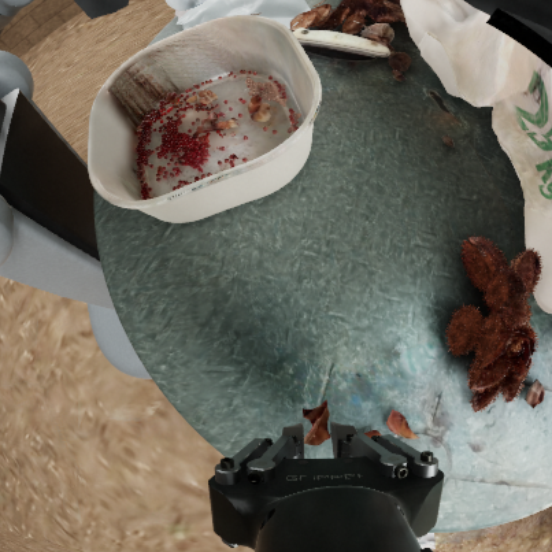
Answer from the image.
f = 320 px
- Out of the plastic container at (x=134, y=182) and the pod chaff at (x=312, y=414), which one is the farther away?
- The plastic container.
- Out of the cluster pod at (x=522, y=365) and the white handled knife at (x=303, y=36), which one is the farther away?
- The white handled knife.
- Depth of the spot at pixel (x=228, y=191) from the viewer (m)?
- 0.250m.
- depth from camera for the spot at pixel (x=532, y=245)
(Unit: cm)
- 21.6cm.
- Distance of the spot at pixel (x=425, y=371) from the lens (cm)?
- 24.1cm.
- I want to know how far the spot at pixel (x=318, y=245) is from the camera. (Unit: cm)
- 27.6cm.
